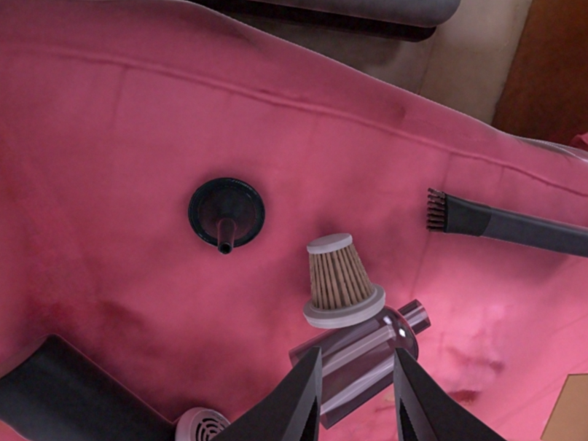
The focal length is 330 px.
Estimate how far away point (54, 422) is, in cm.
15.9
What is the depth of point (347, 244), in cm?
18.9
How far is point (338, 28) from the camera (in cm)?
56.0
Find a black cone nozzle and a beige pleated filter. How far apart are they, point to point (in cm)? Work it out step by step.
Black cone nozzle: pixel (217, 203), depth ~ 17.4 cm
Beige pleated filter: pixel (337, 267), depth ~ 18.5 cm
Offset in the image plane ~ 7.2 cm
Depth offset = 18.5 - 17.4 = 1.1 cm
Total distance = sqrt(offset in the image plane**2 + depth offset**2) = sqrt(7.2**2 + 1.1**2) = 7.3 cm
